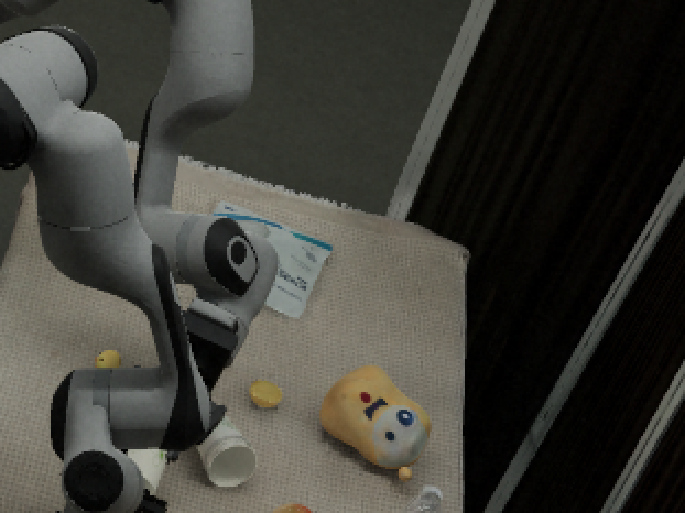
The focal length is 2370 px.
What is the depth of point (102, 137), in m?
2.588
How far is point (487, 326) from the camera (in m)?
4.012
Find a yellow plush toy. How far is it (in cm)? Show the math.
Position in the image: (344, 415)
Opposite edges: (332, 385), (425, 448)
Apparent size = sqrt((425 - 332)^2 + (448 - 385)^2) = 112 px
True size: about 15.6 cm
Depth = focal length * true size / apparent size = 2370 * 15.6 / 112 = 330.1 cm
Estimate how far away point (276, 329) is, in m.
3.533
